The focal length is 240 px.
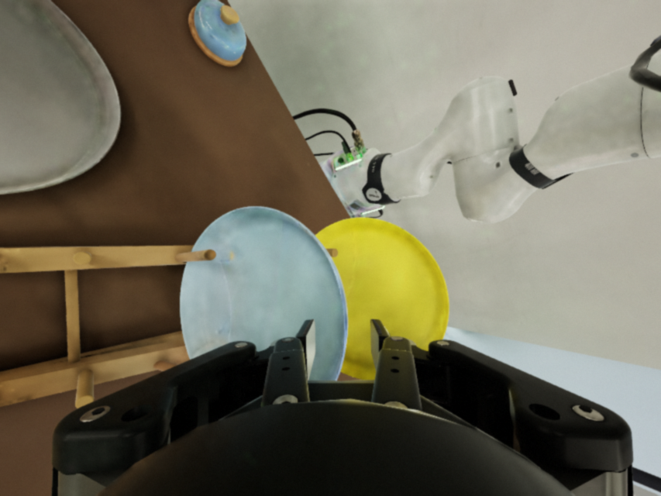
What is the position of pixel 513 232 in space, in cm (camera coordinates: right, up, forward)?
(70.8, 5.9, 86.4)

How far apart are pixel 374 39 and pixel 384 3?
0.08 m

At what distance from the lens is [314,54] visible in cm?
83.3

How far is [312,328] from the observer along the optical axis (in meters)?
0.14

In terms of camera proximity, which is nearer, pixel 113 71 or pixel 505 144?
pixel 113 71

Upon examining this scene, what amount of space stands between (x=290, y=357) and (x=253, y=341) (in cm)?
15.9

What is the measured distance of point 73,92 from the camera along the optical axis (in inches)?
9.07

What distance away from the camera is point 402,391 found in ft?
0.20

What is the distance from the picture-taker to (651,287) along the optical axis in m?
0.73

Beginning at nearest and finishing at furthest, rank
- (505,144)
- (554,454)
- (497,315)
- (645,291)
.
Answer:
(554,454)
(505,144)
(645,291)
(497,315)

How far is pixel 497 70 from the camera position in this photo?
1.965 feet

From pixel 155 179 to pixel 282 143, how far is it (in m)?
0.19

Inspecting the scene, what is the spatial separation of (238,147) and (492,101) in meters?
0.40

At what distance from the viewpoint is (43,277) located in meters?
0.22

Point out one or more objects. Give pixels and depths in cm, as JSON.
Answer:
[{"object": "wooden plate rack", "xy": [41, 382], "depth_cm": 19.6}]

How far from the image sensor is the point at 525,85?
58.8 centimetres

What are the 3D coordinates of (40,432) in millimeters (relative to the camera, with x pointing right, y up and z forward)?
(-246, -158, 216)

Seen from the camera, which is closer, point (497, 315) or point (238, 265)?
point (238, 265)
